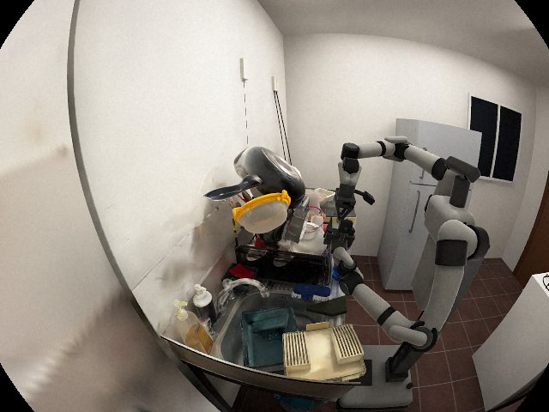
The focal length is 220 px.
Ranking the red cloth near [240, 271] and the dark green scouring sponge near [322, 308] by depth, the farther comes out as the red cloth.
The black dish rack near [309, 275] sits 89.6 cm from the camera.
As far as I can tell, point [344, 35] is 157.3 cm from the camera.
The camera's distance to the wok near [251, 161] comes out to 67.6 cm.
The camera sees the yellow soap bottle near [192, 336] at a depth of 52.0 cm.
